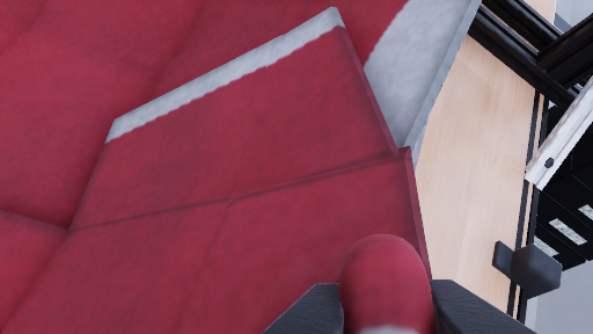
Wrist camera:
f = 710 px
### The spot at [563, 50] — depth?
[1] 163.7 cm
[2] 100.6 cm
[3] 61.8 cm
[3] 61.8 cm

### How far away does the spot at [554, 118] sit from the point where this was shot?
[1] 77.5 cm
[2] 134.2 cm
[3] 44.8 cm
[1] 77.5 cm

### Say the depth of the spot at [592, 237].
[1] 35.1 cm
[2] 51.3 cm
[3] 75.1 cm
[4] 109.8 cm
[3] 75.1 cm

### How far back from the lens is the spot at [63, 55]?
[1] 16.6 cm
[2] 28.9 cm
[2] 28.9 cm

